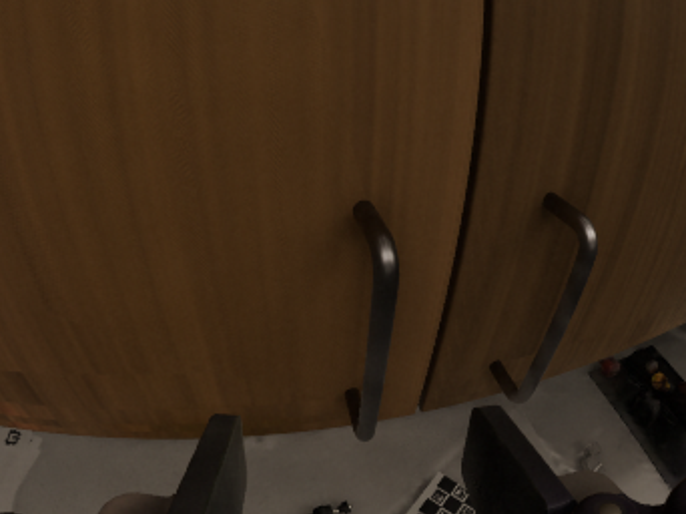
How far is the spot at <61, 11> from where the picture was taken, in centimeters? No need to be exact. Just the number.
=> 8
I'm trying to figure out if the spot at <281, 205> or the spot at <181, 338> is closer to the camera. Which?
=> spot at <281, 205>
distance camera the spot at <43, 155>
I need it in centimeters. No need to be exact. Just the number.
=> 10
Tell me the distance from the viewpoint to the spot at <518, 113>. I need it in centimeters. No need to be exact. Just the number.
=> 13
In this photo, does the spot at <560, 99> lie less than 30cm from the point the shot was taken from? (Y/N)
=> Y.
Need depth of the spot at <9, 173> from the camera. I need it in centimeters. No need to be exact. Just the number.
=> 10
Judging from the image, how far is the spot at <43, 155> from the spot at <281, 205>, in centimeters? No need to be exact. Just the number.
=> 9
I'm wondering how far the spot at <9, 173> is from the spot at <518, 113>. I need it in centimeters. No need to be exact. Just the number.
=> 19
